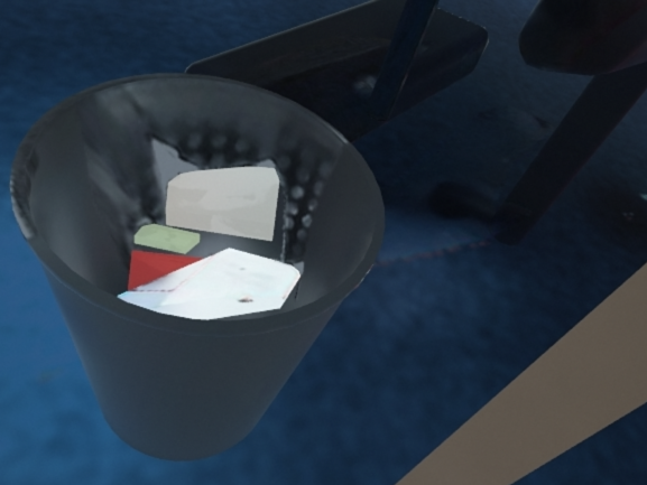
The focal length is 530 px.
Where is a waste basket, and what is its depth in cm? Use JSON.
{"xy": [174, 326], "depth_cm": 27.2}
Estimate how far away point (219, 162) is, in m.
0.467
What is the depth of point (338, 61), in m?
0.629
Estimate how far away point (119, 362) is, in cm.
33.3
